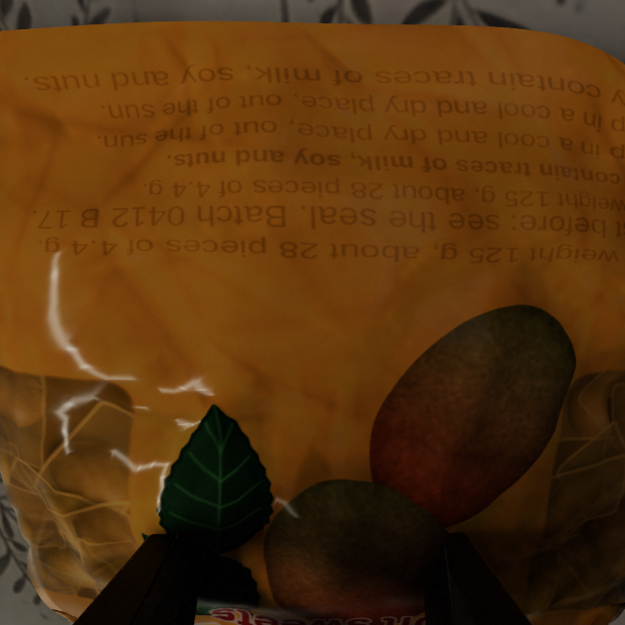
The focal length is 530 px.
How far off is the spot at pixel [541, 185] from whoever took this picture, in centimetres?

8.0

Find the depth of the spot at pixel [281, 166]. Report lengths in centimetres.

7.6

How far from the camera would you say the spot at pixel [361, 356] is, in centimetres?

8.0

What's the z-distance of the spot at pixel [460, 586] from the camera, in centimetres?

7.5

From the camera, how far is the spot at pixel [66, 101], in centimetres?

8.2

